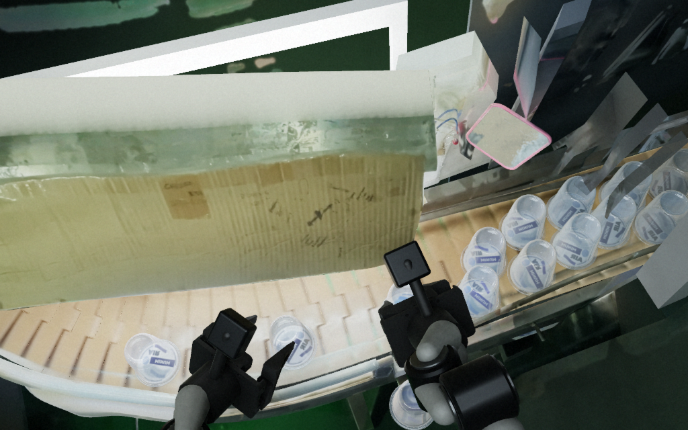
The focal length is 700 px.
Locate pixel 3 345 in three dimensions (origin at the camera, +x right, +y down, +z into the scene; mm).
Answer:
(-502, 192, 1023)

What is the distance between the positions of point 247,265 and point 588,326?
1.629 feet

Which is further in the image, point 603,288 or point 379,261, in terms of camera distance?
point 603,288

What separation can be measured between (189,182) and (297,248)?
15.7cm

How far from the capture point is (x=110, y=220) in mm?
824

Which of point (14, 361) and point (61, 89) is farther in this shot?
point (14, 361)

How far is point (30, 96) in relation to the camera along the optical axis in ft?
2.46

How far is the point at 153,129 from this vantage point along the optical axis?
77.2cm

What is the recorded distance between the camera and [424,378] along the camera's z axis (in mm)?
689

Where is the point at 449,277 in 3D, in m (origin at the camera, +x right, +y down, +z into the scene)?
(0.155, 0.092, 1.017)

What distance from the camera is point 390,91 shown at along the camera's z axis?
0.76 m

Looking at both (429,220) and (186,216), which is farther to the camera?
(429,220)

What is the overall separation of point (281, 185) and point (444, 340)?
0.26 meters

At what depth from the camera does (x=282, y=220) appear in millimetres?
838

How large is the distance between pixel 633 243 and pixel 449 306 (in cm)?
37.1

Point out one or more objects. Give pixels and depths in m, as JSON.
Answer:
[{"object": "pink edged plate", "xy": [517, 133], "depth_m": 0.833}, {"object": "curved guide rail", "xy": [81, 398], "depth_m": 0.955}, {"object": "long rectangular panel", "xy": [100, 218], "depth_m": 0.822}, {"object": "clear plastic water cup", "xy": [149, 357], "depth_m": 0.919}]

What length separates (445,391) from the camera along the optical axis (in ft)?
2.15

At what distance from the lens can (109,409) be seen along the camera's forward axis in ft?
3.22
